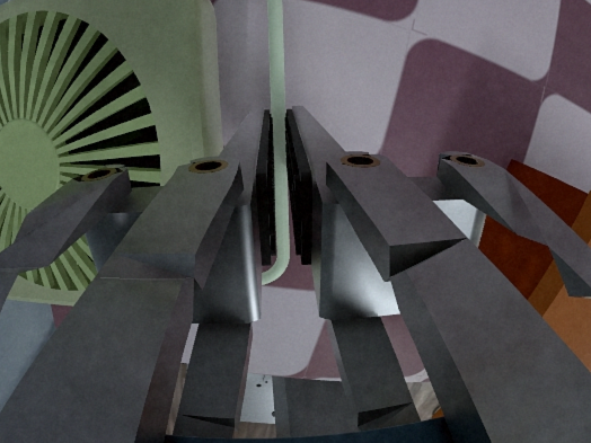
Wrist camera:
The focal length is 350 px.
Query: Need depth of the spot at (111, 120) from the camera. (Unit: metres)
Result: 0.114 m.
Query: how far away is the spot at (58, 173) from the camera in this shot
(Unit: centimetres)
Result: 10.3 cm.
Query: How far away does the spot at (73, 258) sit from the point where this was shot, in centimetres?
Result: 12.3 cm.
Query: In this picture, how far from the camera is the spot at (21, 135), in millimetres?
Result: 96 mm.
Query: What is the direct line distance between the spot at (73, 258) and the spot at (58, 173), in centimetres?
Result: 3.9 cm.
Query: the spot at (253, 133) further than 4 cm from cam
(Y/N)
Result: Y.
